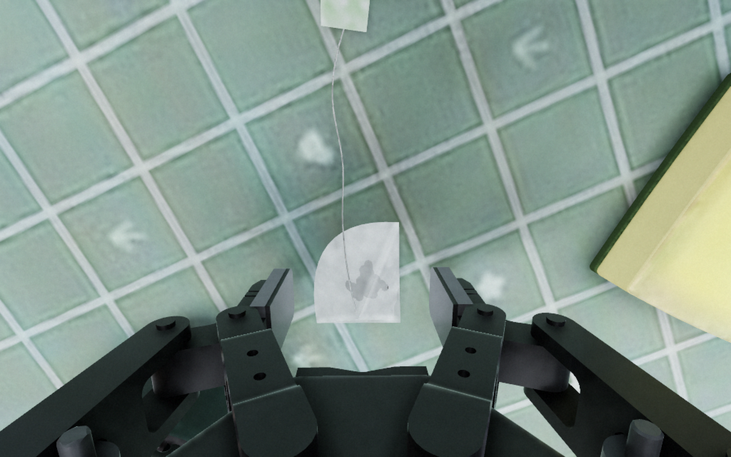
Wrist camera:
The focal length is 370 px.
Question: The spot at pixel (x=51, y=76): how far in front of the fingers, along the direction the hand points? A rough figure will do.
Answer: 1 in from the fingertips.

Question: Quick check: fingertips to the spot at pixel (x=550, y=98), along the approach axis, how far? A rough figure will do.
Answer: Estimated 1 in.

Question: Tell me the up/down offset of the spot at pixel (x=51, y=76) relative to the end effector's line of sight in the wrist image. A rough figure will do.
Answer: Just 3 in up.

Question: Determine the displacement, expressed in the gripper frame, that brings the fingertips to the spot at pixel (x=547, y=310). A rough figure will do.
Answer: 4 in to the right, 1 in down and 1 in forward from the fingertips.

Question: I need to point straight at the spot at pixel (x=550, y=98). How much left/right, how much up/down? A rough figure will do.
Answer: Just 3 in to the right and 3 in up.

